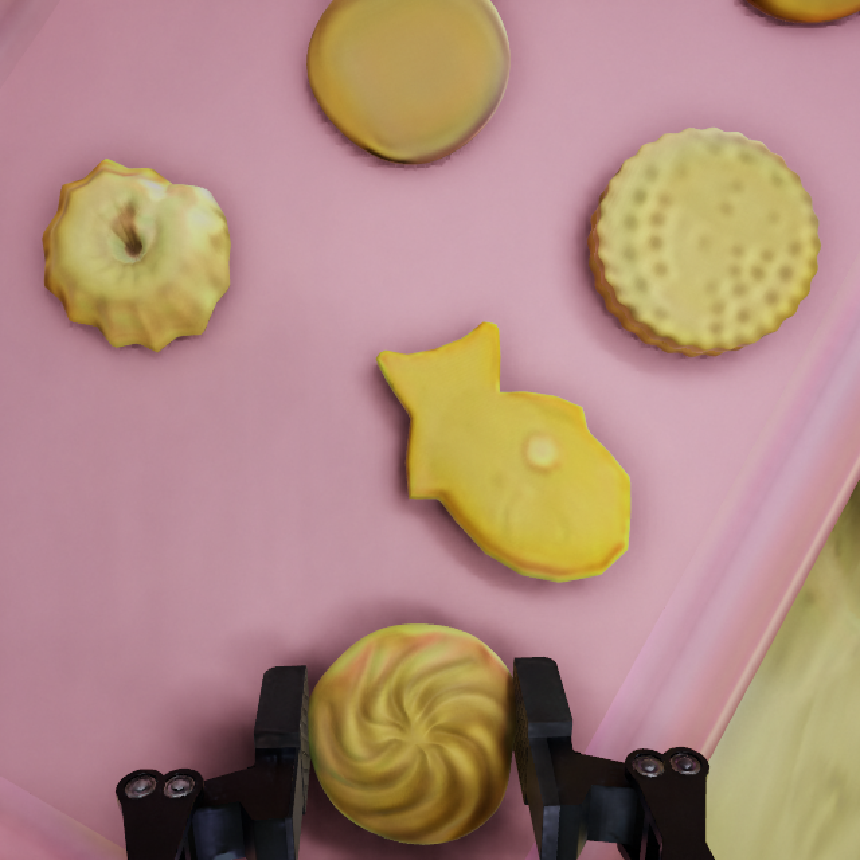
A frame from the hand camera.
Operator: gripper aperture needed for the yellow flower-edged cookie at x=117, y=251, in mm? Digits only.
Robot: 38
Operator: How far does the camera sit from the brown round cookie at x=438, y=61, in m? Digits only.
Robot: 0.203
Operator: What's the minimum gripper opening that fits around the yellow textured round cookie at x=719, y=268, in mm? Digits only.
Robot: 47
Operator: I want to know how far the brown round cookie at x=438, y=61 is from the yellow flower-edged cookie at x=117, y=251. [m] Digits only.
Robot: 0.079
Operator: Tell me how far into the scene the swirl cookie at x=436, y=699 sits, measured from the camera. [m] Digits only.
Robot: 0.168
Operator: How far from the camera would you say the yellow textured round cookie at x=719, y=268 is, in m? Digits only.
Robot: 0.197
